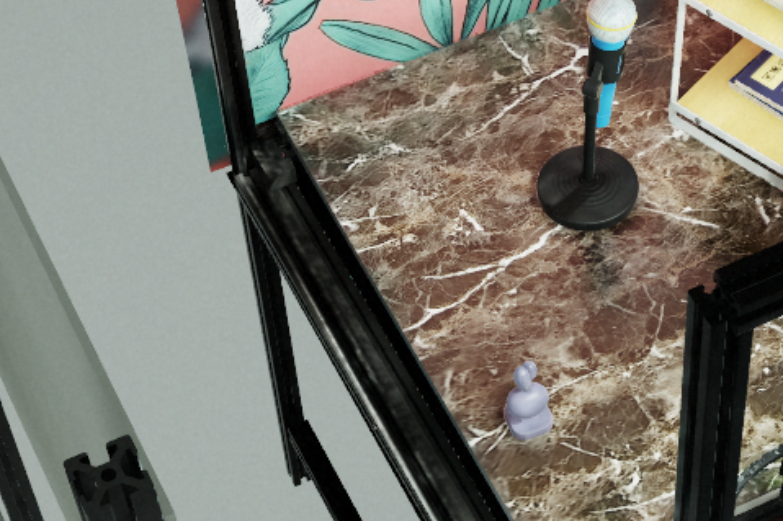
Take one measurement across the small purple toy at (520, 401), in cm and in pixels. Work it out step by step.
Physical span ≈ 4.5 cm
Opposite edges: (505, 407), (547, 393)
Span in the image = √((547 − 505)² + (407 − 393)²) = 44 px
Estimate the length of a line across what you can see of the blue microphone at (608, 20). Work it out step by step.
Physical span ≈ 5.0 cm
Opposite edges: (587, 20), (635, 20)
Span in the image = 635 − 587 = 48 px
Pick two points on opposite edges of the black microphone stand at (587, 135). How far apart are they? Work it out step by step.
Physical span ≈ 19.7 cm
Opposite edges: (587, 58), (587, 231)
Span in the image = 231 − 58 = 173 px
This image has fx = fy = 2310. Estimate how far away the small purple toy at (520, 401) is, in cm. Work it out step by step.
Distance from the camera = focal length × physical span / span in the image = 2310 × 4.5 / 44 = 236.2 cm
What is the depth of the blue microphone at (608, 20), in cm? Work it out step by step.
Distance from the camera = focal length × physical span / span in the image = 2310 × 5.0 / 48 = 240.6 cm
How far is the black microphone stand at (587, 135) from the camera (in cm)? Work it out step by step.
Distance from the camera = focal length × physical span / span in the image = 2310 × 19.7 / 173 = 263.0 cm
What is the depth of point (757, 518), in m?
2.360
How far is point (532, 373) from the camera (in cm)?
233.6
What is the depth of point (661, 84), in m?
2.650
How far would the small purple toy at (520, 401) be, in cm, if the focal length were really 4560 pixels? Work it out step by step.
Distance from the camera = focal length × physical span / span in the image = 4560 × 4.5 / 44 = 466.4 cm
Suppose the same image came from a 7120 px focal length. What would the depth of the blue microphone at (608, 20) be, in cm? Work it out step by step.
Distance from the camera = focal length × physical span / span in the image = 7120 × 5.0 / 48 = 741.7 cm
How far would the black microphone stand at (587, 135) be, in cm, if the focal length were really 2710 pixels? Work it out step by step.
Distance from the camera = focal length × physical span / span in the image = 2710 × 19.7 / 173 = 308.6 cm
